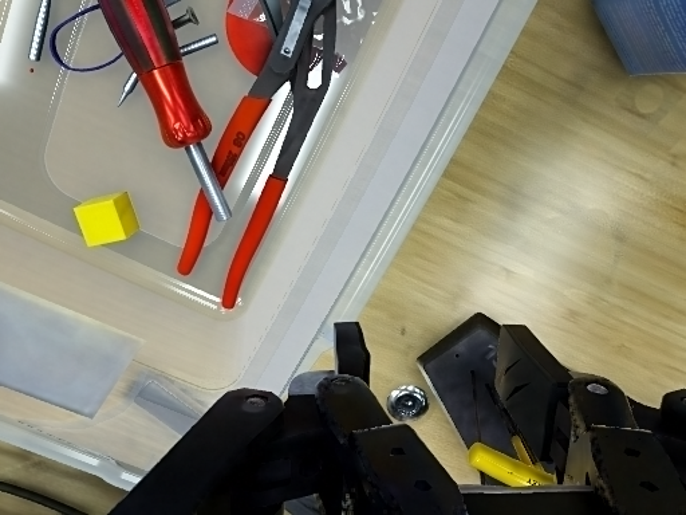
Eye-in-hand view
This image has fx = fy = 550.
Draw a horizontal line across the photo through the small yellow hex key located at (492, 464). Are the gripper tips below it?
No
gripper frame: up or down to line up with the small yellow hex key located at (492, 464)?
Down
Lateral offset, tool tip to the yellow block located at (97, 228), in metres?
Left by 0.167 metres
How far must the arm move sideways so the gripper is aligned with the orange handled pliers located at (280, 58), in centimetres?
Left by 5.3 centimetres
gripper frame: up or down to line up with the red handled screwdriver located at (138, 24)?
Up
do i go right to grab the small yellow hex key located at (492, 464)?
Yes
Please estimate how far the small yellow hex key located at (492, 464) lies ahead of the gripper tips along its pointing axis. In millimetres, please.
85 millimetres
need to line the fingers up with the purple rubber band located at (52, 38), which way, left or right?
Left
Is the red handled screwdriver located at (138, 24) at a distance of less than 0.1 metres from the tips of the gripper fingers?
No
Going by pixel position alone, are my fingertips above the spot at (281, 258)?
No
